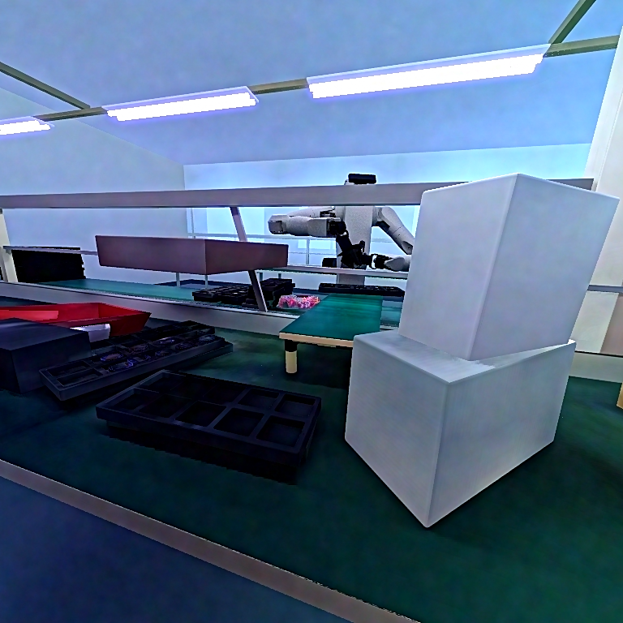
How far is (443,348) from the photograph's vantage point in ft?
1.243

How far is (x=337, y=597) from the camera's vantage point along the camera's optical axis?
0.265 metres

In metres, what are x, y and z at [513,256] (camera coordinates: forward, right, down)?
(0.323, 0.249, -0.067)

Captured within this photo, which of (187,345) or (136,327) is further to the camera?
(136,327)

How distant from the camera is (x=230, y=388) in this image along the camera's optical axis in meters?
0.552

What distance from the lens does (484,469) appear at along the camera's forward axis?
14.51 inches

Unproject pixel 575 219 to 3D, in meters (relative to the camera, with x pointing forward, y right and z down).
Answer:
(0.352, 0.354, -0.123)

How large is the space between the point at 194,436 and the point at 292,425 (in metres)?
0.155

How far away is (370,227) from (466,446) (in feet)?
5.204

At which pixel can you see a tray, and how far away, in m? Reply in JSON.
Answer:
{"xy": [227, 406], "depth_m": 0.473}

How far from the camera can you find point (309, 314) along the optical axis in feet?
2.657

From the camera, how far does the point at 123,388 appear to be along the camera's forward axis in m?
0.600

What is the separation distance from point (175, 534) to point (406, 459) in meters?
0.301

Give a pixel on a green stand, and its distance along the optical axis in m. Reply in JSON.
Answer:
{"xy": [328, 327], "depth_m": 0.682}

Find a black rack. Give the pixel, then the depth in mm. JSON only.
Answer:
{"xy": [327, 290], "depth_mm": 1228}

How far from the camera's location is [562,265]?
370 mm

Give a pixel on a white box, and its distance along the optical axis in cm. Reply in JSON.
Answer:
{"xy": [414, 388], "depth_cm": 33.2}

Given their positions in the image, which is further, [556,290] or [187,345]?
[187,345]

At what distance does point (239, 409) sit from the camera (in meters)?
0.467

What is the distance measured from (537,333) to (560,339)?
0.238 feet

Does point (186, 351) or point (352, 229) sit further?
point (352, 229)
